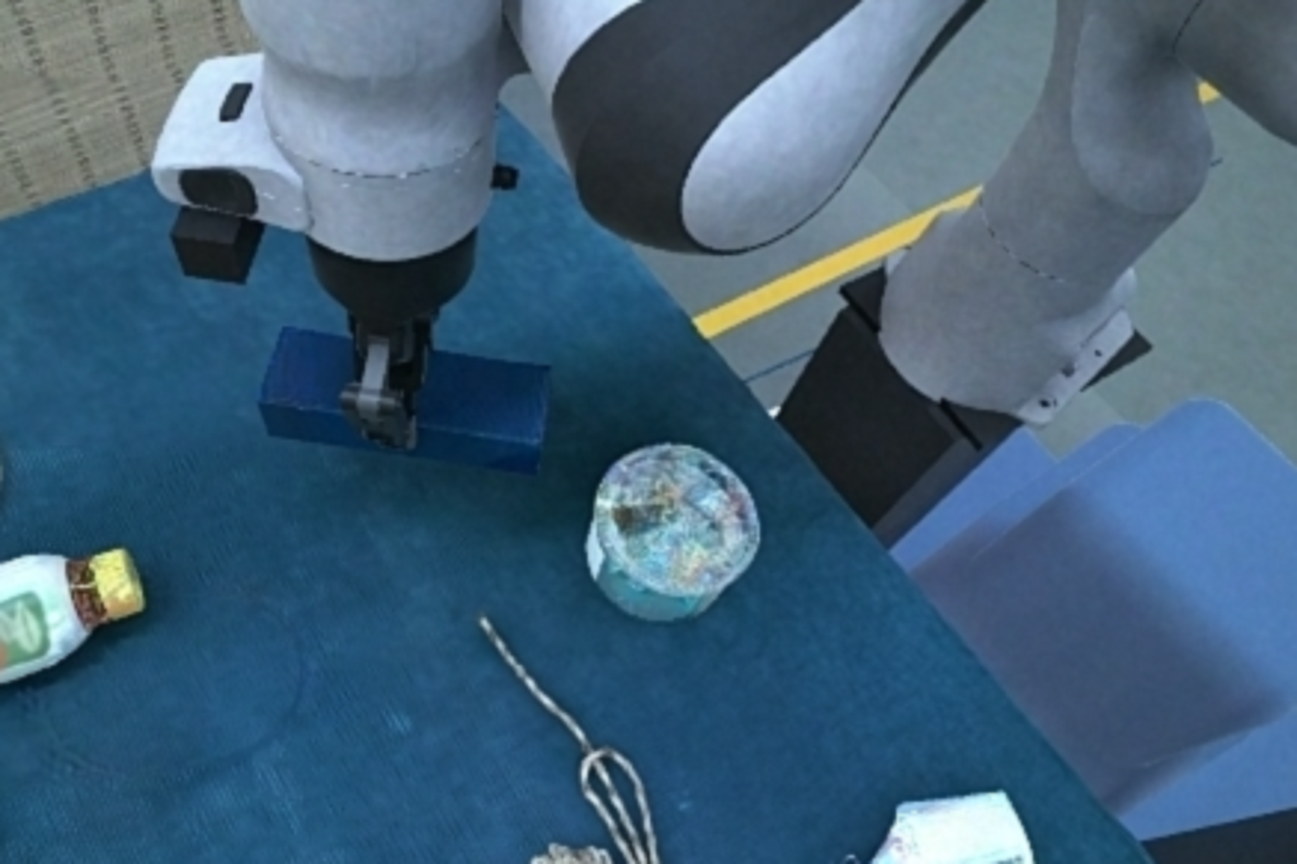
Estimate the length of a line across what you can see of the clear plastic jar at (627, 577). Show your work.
True size ≈ 8.0 cm
Edge pixels: (587, 557), (699, 614)
Size in the image = √((699 - 587)² + (614 - 557)²) = 126 px
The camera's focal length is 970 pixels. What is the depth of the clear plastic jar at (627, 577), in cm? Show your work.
Depth = focal length · true size / size in the image = 970 · 8.0 / 126 = 61.6 cm
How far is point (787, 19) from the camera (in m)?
0.251
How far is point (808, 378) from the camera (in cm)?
86.8
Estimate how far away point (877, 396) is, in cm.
79.7
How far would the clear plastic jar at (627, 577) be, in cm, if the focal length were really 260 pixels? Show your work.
Depth = focal length · true size / size in the image = 260 · 8.0 / 126 = 16.5 cm
